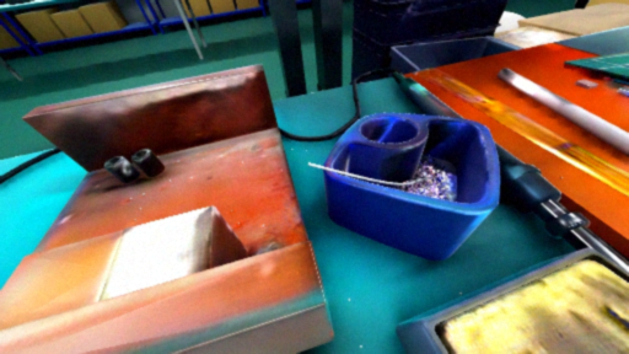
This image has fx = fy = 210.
The camera sees the blue container located at (x=402, y=213) at a depth of 9.2cm.
The camera sees the surface at (x=504, y=134) at a depth of 15.8cm.
The camera sees the soldering iron cable located at (x=337, y=132) at a depth of 18.5cm.
The camera sees the green circuit board located at (x=607, y=64) at a depth of 20.2cm.
The camera sees the slender whitish rod located at (x=609, y=138) at a depth of 13.7cm.
